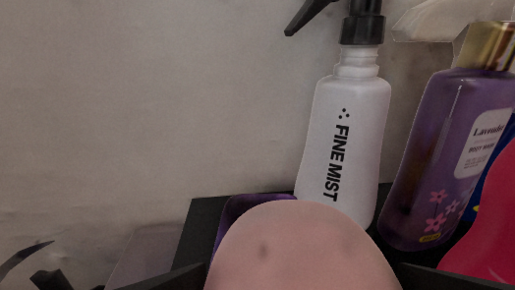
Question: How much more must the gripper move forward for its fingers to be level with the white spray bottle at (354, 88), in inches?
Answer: About 3.0 in along the axis.

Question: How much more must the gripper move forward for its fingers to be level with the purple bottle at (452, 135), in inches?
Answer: About 2.6 in along the axis.

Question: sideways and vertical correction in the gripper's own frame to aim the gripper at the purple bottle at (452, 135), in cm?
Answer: Move the gripper 11.2 cm to the right and 5.2 cm up.

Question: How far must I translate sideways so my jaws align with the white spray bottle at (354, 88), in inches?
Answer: Estimate: 2.0 in to the right.

